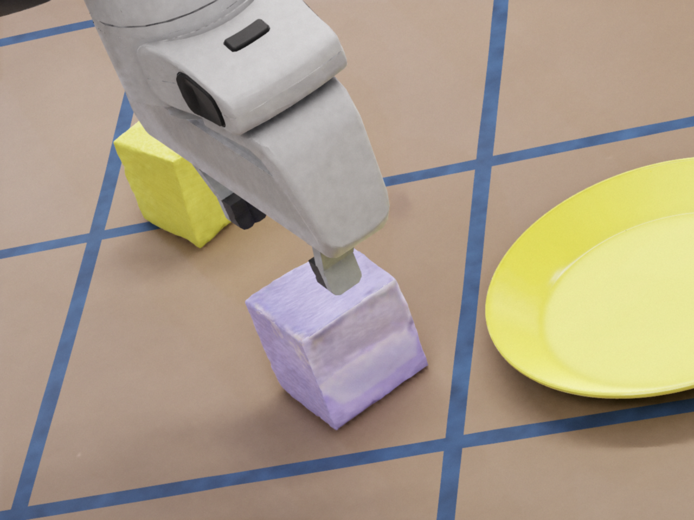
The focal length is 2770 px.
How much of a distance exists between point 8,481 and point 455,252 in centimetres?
26.7

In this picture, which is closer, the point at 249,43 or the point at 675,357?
the point at 249,43

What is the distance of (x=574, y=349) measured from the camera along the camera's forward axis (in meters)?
1.388

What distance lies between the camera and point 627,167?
1505mm

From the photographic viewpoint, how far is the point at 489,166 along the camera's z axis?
154.5cm

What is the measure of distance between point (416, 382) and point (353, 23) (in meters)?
0.369

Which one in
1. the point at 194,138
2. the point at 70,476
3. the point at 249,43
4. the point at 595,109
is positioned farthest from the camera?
the point at 595,109

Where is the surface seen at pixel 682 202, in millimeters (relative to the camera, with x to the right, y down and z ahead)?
(176, -30, 1451)

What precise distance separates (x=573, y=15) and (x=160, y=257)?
11.33 inches

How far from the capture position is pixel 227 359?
1.477 meters

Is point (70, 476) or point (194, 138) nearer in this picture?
point (194, 138)

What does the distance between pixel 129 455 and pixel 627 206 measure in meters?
0.291

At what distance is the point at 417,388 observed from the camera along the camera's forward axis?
1.408 metres

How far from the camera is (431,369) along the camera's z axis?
1.417 m

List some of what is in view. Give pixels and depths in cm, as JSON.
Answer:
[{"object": "purple block", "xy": [351, 331], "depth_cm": 138.0}]

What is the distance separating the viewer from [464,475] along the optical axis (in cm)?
134.3

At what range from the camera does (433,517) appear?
132.6 cm

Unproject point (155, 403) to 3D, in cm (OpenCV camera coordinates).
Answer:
(-10.1, 7.6, 146.6)
